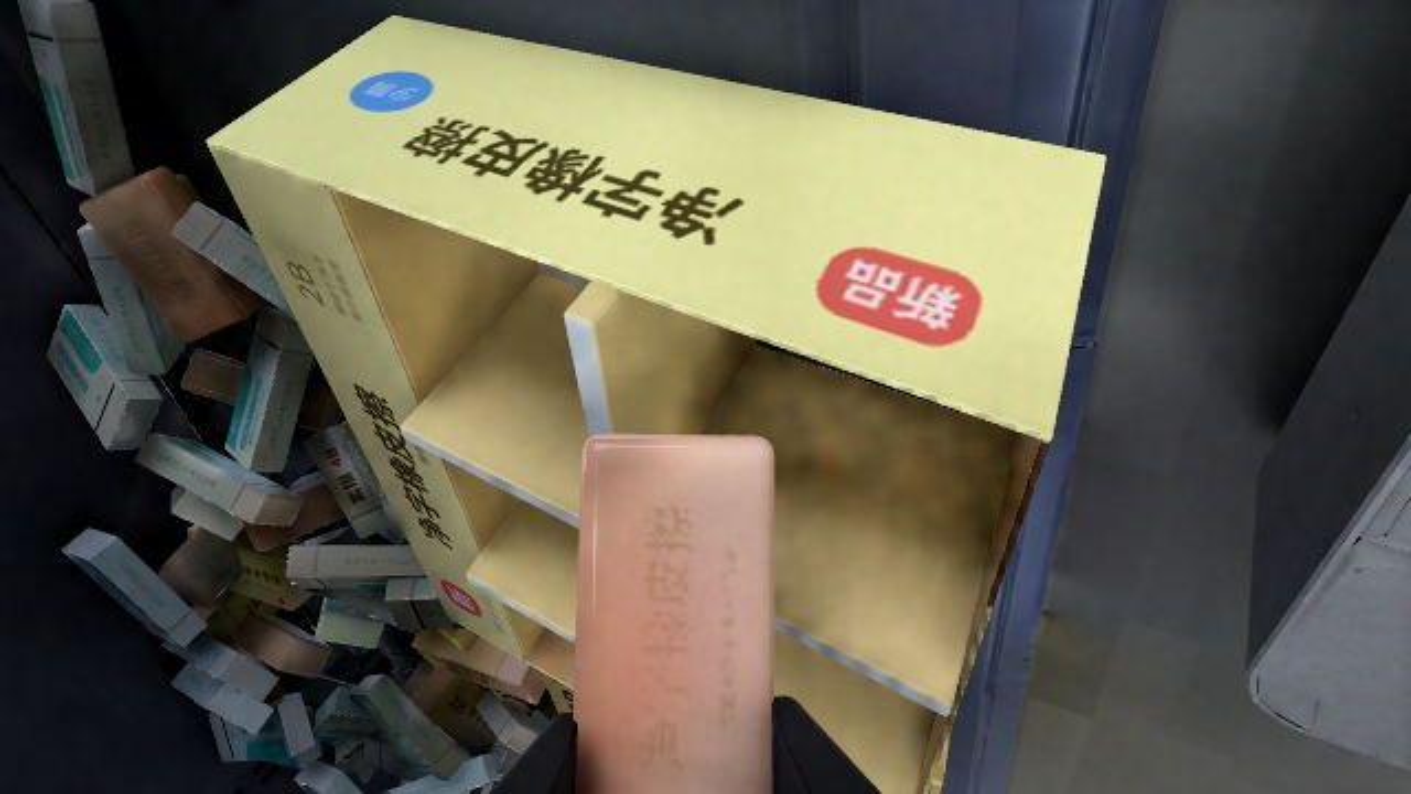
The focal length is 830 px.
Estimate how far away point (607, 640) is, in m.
0.102
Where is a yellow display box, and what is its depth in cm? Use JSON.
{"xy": [393, 237], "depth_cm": 16.2}
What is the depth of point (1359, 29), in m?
0.507
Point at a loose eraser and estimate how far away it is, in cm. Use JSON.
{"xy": [281, 351], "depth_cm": 28.0}
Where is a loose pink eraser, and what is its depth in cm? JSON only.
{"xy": [660, 607], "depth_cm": 10.3}
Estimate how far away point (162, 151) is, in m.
0.272
